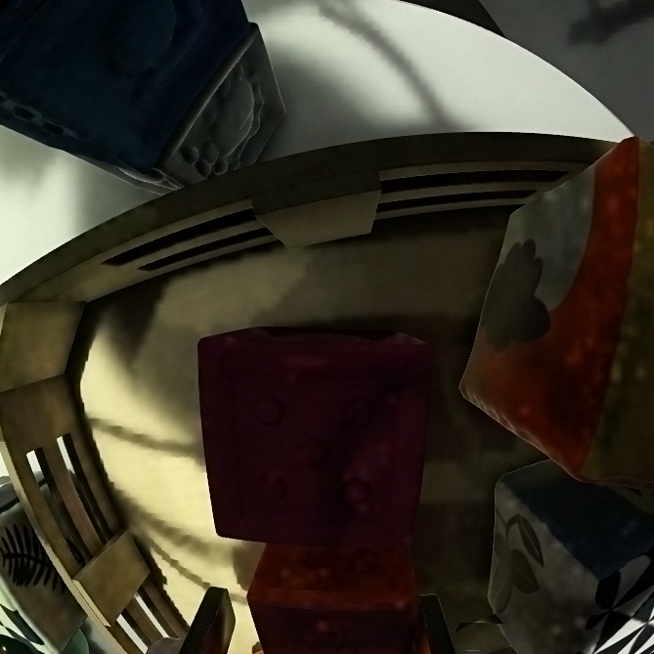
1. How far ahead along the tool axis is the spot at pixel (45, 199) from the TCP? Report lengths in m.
about 0.04 metres
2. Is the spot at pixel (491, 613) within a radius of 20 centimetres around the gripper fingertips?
yes
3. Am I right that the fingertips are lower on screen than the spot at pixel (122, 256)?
yes
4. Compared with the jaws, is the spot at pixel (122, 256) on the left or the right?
left
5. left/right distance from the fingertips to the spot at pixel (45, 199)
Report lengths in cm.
16 centimetres left
